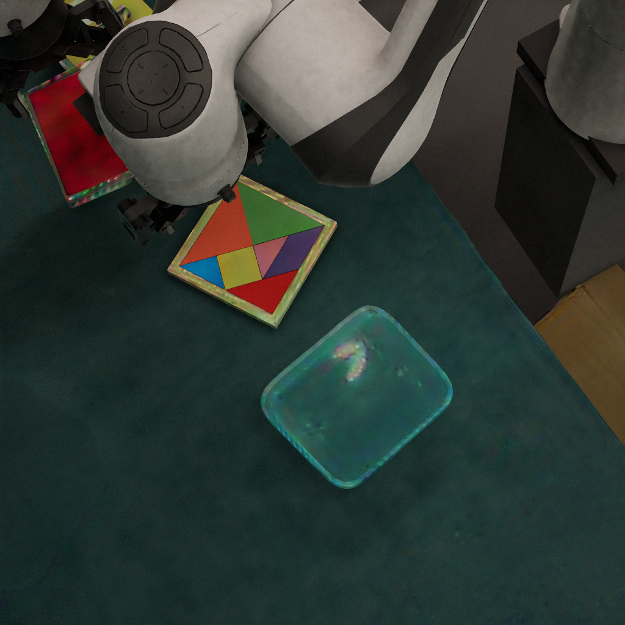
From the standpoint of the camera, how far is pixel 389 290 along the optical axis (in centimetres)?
122.6

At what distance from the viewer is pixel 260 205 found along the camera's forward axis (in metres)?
1.25

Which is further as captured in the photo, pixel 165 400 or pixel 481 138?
pixel 481 138

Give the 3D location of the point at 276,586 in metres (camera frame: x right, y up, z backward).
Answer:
(-0.031, -0.237, -1.138)

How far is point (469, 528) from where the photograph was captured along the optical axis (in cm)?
114.5

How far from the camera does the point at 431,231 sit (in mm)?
1243

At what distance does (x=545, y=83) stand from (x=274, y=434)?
1.407ft

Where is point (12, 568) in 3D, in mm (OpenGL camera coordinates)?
(-264, -225, -1158)

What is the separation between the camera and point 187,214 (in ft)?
4.15

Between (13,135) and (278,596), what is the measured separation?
0.53 m

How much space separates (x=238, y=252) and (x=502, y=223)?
68.4cm

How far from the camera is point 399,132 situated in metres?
0.81

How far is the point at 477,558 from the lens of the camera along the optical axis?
1.14 meters

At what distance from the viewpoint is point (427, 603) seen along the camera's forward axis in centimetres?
112.6

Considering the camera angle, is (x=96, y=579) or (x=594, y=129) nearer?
(x=96, y=579)

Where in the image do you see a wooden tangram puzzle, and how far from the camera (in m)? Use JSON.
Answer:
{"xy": [197, 283], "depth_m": 1.231}

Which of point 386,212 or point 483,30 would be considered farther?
point 483,30

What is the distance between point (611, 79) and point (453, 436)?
0.35 meters
